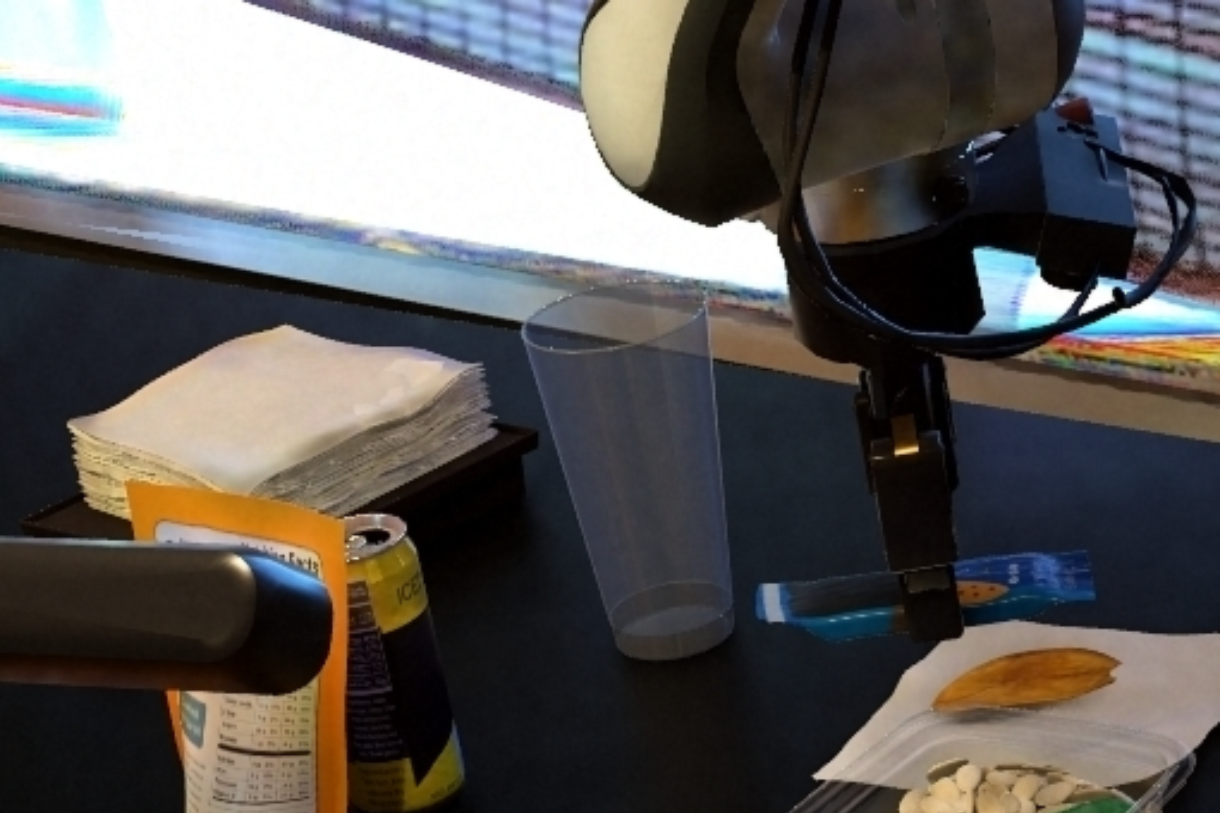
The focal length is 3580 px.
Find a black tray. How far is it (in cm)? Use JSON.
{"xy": [491, 474], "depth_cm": 202.7}
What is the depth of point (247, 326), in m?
2.419
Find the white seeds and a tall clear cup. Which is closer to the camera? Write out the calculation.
White seeds: pixel (986, 804), depth ~ 149.8 cm
Tall clear cup: pixel (637, 367), depth ~ 172.8 cm
Comparison: 149.8 < 172.8
Answer: white seeds
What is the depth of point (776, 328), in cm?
299.4
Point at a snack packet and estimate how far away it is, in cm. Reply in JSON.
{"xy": [1003, 598], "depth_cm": 145.4}
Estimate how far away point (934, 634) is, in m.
1.454
